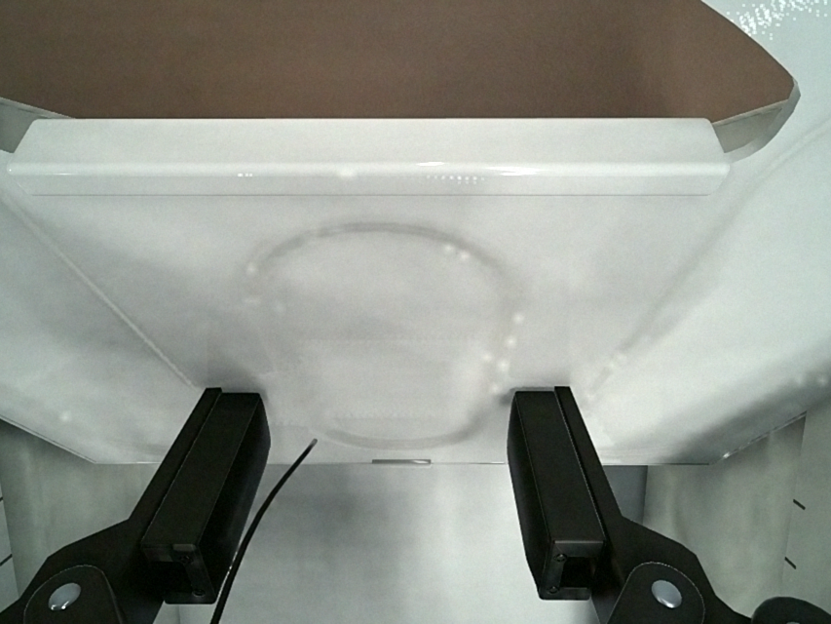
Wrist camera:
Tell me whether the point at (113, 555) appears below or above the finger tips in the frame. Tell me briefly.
In the frame, the point at (113, 555) is below the finger tips.
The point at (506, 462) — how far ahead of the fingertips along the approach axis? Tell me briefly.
Looks like 0.031m.
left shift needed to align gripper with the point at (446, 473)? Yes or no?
No.
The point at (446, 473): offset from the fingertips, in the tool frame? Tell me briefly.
It's 0.024m right, 0.113m down and 0.071m forward.
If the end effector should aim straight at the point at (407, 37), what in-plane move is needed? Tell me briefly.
It needs 0.003m right and 0.088m up.
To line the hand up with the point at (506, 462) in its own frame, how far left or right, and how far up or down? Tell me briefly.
The gripper should go 0.044m right and 0.062m down.
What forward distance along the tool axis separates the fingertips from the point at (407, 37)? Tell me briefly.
About 0.160m.
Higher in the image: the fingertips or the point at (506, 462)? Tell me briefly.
The fingertips are higher in the image.
